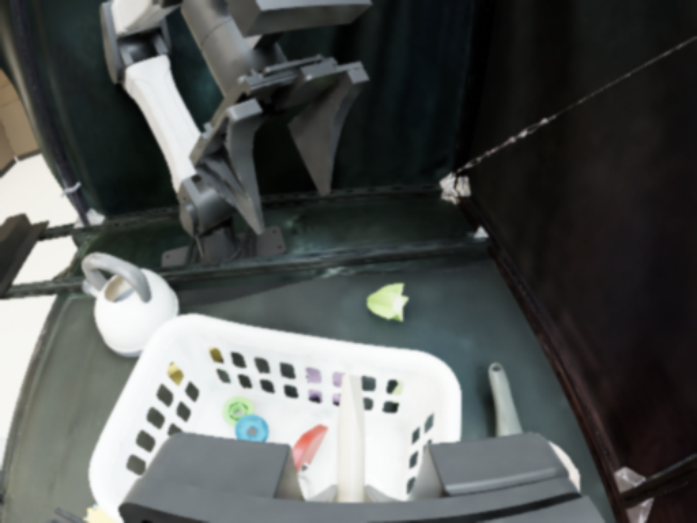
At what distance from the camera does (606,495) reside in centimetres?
25.4

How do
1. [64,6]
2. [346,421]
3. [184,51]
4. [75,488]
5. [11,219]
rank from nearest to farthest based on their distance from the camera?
[346,421] → [75,488] → [64,6] → [184,51] → [11,219]

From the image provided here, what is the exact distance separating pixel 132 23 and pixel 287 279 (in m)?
0.413

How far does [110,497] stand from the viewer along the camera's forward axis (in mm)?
176

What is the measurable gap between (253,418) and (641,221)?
1.427 feet

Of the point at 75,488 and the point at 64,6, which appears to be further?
the point at 64,6

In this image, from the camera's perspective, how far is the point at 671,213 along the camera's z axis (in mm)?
217

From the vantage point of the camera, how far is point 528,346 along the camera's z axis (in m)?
0.410

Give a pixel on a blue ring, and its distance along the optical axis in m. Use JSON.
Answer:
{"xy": [244, 422], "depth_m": 0.308}

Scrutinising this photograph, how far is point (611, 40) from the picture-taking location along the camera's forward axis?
0.235 metres

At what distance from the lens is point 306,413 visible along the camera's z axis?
0.346m

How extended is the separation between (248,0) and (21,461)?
54.3cm

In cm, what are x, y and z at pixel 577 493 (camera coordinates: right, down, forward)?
(2.9, 3.0, 3.1)

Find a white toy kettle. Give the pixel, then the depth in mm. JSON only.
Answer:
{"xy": [132, 322], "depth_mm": 364}

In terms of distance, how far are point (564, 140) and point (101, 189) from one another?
758 mm

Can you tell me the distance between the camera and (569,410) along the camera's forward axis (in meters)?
0.339

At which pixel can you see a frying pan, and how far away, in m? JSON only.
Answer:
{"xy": [501, 402], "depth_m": 0.319}

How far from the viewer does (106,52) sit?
35.7cm

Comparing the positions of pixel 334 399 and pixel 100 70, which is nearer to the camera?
pixel 334 399

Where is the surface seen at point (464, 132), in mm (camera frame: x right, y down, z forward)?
(203, -224, 559)
